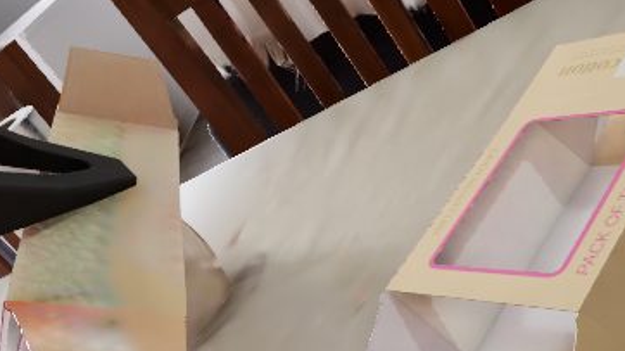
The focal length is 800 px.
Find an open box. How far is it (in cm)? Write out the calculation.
Location: (92, 270)
Opposite edges: (5, 295), (186, 316)
Size in the image = √((186 − 5)² + (316 − 295)²) = 182 px
True size ≈ 4.7 cm
Distance = focal length × true size ÷ size in the image = 800 × 4.7 ÷ 182 = 20.7 cm
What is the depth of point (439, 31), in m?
1.557
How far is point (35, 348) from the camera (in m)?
0.186
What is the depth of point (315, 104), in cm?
166.3
